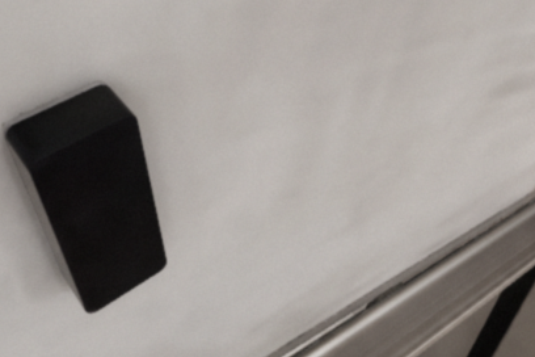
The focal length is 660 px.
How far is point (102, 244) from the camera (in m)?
0.322
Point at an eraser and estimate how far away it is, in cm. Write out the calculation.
Pixel: (100, 177)
Edge pixels: (39, 220), (148, 174)
Size in pixels = √((148 - 39)² + (220 - 174)²) = 118 px
Actual size ≈ 5.3 cm
Distance from the camera = focal length · actual size / size in pixels = 660 · 5.3 / 118 = 29.6 cm
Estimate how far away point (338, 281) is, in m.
0.643
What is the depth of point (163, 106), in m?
0.339
